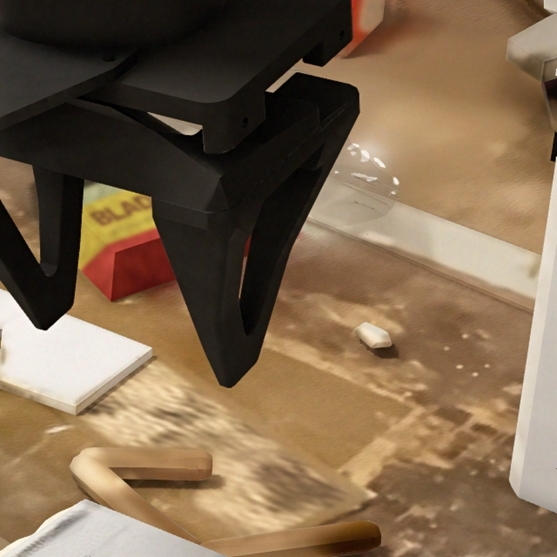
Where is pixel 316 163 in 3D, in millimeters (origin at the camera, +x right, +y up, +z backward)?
(9, 28, -525)

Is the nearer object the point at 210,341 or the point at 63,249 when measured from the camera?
the point at 210,341

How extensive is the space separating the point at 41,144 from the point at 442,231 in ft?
1.810

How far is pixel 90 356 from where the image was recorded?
2.948ft

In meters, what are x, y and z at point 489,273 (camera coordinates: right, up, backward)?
(0.098, 0.002, -1.003)

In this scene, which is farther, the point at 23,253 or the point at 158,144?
the point at 23,253

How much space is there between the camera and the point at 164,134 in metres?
0.488

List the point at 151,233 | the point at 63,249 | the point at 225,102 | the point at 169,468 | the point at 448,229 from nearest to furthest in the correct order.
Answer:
1. the point at 225,102
2. the point at 63,249
3. the point at 169,468
4. the point at 151,233
5. the point at 448,229

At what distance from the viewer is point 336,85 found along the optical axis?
534 mm

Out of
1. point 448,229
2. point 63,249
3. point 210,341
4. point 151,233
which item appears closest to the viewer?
point 210,341

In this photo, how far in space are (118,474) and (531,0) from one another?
1.995 feet

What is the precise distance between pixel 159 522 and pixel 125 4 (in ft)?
1.086

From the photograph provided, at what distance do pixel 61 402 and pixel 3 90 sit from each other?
40.2 centimetres

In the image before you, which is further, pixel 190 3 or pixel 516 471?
pixel 516 471

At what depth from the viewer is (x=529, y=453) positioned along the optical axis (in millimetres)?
829

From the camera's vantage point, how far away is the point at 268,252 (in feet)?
1.786

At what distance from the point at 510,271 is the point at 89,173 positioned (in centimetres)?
53.0

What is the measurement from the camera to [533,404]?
0.819 metres

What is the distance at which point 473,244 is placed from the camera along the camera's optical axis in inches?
40.50

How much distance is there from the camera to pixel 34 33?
492 millimetres

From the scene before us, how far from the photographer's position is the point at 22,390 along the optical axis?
872mm

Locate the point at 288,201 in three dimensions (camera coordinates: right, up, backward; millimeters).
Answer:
(2, 19, -539)
